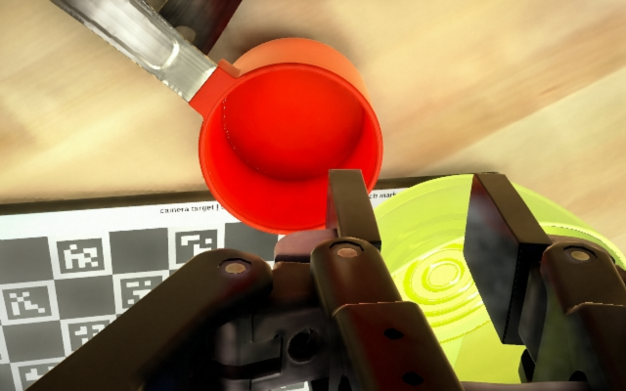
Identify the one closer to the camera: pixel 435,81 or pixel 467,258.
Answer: pixel 467,258
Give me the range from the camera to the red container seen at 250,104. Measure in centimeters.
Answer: 24.2 cm
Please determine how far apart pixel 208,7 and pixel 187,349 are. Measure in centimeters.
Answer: 13.0 cm
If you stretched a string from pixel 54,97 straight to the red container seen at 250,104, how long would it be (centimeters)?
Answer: 6.0 cm
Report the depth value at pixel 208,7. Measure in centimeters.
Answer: 20.9 cm
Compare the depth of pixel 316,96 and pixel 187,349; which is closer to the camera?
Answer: pixel 187,349
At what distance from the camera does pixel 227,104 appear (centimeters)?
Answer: 24.2 cm
